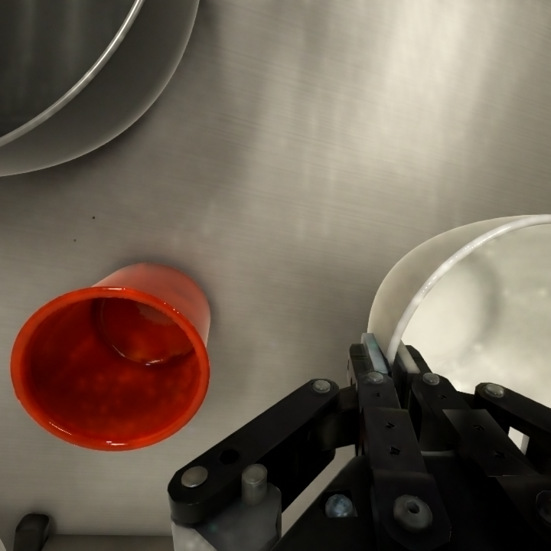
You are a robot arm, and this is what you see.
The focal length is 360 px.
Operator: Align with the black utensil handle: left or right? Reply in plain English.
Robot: Pretty sure it's left.
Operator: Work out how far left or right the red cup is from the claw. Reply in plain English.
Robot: About 15.6 cm left.
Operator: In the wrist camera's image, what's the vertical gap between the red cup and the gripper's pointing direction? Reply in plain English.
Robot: That's 5.1 cm down, gripper frame.
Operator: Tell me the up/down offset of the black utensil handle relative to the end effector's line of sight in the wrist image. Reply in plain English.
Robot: Go 18.4 cm down.
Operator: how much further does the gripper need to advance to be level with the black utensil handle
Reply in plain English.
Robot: That'd be 5.3 cm.
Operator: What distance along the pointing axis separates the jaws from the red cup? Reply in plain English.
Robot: Around 5.8 cm forward.
